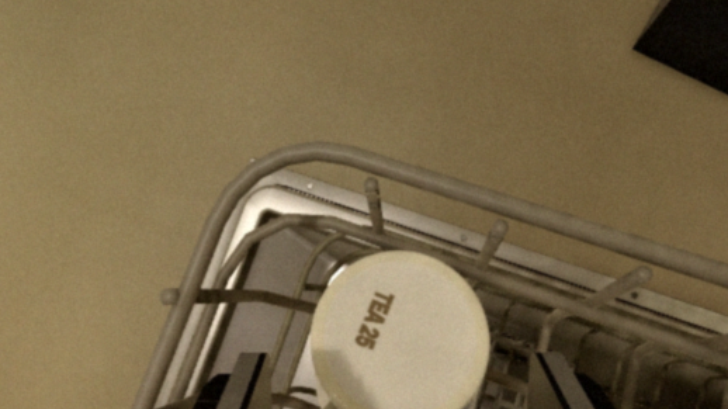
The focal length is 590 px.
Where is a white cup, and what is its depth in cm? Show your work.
Location: (420, 356)
Opposite edges: (312, 359), (479, 387)
Apparent size = √((479 − 312)² + (387 − 359)²) = 169 px
Physical size ≈ 5.0 cm
Distance = focal length × physical size ÷ apparent size = 590 × 5.0 ÷ 169 = 17.5 cm
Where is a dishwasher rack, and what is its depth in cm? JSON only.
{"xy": [381, 167], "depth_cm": 16.1}
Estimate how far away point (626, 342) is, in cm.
54.7
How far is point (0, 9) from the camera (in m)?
0.904
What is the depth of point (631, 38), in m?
0.780
